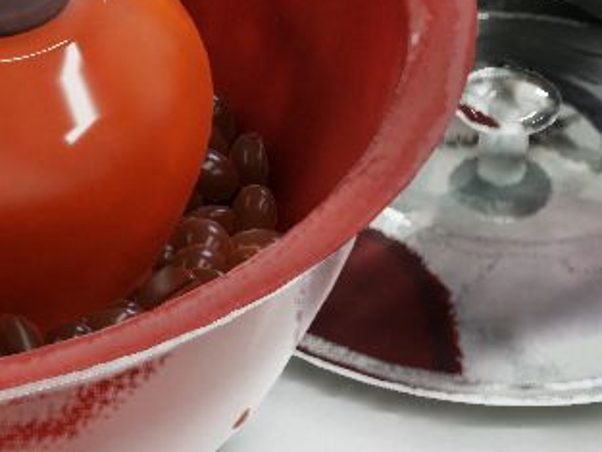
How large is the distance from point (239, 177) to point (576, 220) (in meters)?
0.046

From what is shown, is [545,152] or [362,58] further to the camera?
[545,152]

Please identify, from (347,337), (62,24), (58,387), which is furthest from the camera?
(347,337)

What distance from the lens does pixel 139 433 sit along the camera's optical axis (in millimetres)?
456

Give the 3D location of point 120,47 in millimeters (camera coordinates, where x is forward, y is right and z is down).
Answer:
(484, -22, -22)

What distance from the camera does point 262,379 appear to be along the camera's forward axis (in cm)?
47.7

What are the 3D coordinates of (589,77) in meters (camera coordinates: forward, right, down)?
(0.560, 0.040, -0.021)

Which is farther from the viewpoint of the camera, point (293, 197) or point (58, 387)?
point (293, 197)

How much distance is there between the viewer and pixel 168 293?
1.622ft

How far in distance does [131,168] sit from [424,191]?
2.64 inches

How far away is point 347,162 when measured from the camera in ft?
1.664

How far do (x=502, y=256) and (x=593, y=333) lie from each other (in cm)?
1.6

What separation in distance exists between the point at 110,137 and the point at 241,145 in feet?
0.160

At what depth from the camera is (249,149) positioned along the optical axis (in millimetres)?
524

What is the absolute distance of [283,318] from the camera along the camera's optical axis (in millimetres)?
465

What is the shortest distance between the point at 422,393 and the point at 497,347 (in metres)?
0.013

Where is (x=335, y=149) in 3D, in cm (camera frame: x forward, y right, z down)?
(51.3, 0.4, -1.0)

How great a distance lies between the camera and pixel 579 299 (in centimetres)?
52.3

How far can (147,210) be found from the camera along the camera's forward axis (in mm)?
485

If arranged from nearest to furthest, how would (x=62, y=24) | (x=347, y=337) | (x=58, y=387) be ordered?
(x=58, y=387) → (x=62, y=24) → (x=347, y=337)

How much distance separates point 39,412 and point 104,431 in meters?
0.013

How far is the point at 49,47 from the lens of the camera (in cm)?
47.8

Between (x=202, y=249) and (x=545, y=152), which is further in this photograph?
(x=545, y=152)
